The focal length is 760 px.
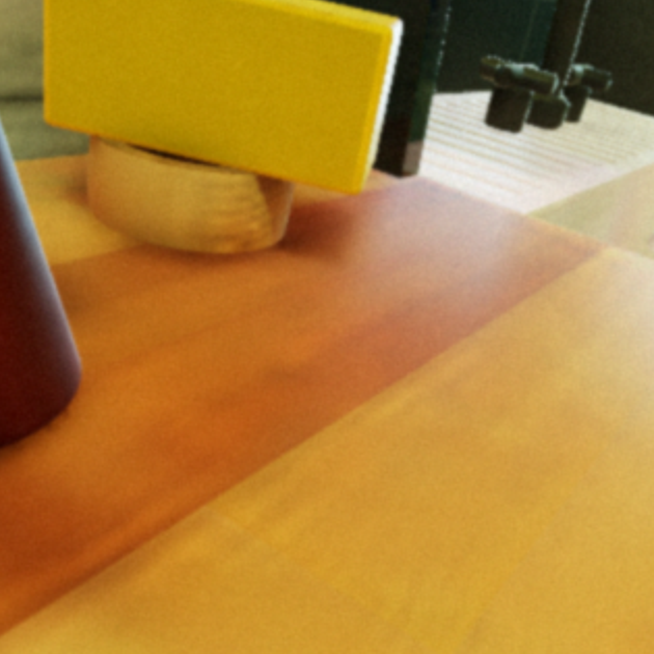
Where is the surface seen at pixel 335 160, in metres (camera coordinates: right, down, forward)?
(0.002, -0.029, 0.140)

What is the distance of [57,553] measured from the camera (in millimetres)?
72

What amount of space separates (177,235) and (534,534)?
0.087m

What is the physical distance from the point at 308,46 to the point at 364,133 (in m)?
0.017

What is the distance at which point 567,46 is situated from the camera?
14.22 inches

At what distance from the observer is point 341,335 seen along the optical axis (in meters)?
0.127

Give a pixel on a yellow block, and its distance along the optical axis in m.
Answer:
(241, 55), 0.135 m

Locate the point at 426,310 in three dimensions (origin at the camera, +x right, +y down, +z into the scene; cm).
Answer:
(1.9, -0.3, 14.4)

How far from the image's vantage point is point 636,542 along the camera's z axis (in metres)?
0.090

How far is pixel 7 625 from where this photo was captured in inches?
2.51

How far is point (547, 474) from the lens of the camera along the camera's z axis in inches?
3.95

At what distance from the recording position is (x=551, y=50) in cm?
36.4

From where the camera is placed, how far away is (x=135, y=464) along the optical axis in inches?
3.42

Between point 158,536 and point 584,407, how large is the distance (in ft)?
0.240
